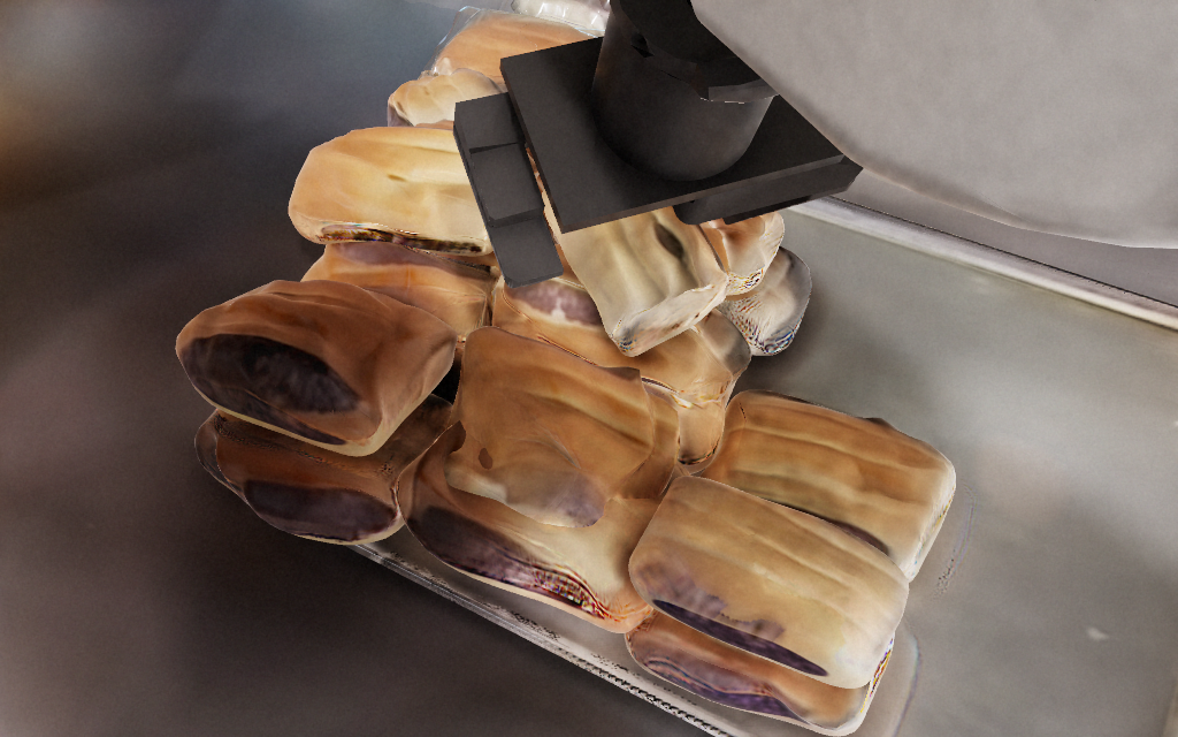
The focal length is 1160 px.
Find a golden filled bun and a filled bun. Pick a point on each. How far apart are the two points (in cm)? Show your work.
Golden filled bun: at (521, 415), depth ≈ 49.8 cm
Filled bun: at (477, 537), depth ≈ 48.4 cm
Offset across the image ≈ 5.4 cm
Depth offset = 49.8 - 48.4 = 1.4 cm
Straight-line distance = √(offset across the image² + depth offset²) = √(5.4² + 1.4²) = 5.6 cm
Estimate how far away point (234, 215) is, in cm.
71.2
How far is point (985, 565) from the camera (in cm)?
52.6
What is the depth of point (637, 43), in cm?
32.7
